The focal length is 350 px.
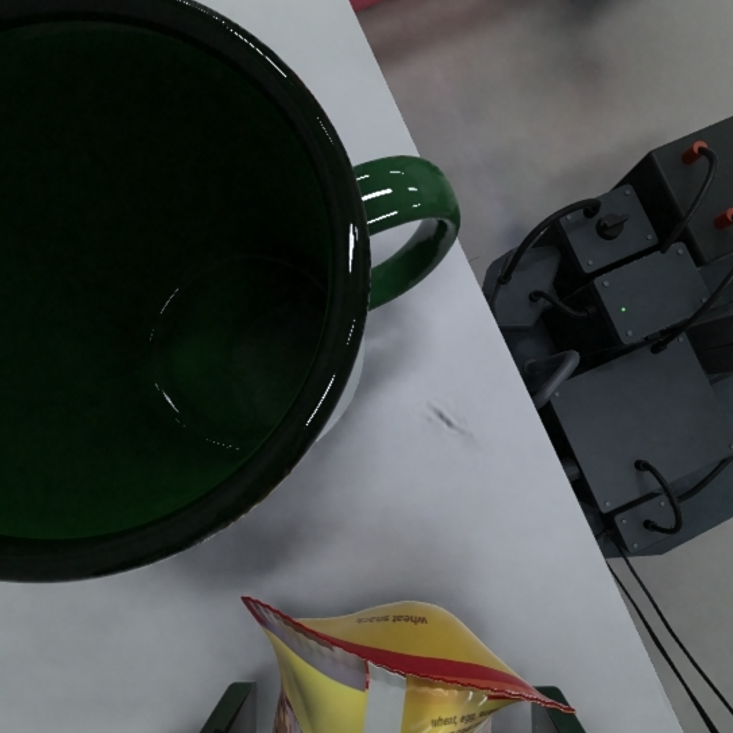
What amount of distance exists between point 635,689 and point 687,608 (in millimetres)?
775

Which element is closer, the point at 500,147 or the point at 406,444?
the point at 406,444

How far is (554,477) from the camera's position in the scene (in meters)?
0.120

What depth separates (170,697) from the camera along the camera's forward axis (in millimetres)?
121

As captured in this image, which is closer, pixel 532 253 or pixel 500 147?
pixel 532 253

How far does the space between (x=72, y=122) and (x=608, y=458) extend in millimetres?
570

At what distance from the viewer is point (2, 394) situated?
0.082 metres

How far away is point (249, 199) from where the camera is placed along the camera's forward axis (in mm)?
105

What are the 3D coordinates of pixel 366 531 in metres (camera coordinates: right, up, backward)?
(0.001, -0.059, -0.123)

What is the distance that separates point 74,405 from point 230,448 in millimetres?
44

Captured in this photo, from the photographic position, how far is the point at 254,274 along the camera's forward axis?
0.438 ft

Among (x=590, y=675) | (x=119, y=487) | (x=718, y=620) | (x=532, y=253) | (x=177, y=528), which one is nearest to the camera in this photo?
(x=177, y=528)

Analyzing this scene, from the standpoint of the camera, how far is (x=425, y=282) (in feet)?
0.435

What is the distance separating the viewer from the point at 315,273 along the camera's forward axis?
0.434 feet

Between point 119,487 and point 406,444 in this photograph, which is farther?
point 406,444

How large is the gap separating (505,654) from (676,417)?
0.513m

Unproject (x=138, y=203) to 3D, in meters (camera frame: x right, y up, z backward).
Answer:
(-0.060, 0.043, -0.103)

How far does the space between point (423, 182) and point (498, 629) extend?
5.52 inches

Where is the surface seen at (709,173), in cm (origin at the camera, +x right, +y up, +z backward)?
(38.4, 21.4, -37.9)

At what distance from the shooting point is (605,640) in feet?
0.367

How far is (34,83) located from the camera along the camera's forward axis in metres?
0.071

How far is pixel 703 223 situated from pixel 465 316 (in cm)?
50.1

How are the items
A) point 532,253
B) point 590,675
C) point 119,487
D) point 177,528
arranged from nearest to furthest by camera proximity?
point 177,528, point 119,487, point 590,675, point 532,253
